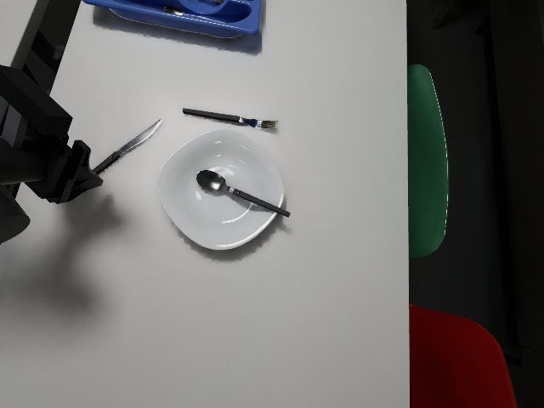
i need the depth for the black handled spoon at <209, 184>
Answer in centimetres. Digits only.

49.6

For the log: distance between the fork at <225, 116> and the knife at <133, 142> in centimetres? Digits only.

18.5

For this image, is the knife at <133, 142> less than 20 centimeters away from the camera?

no

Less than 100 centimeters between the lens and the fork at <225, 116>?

yes

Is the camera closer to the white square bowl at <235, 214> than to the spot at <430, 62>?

yes

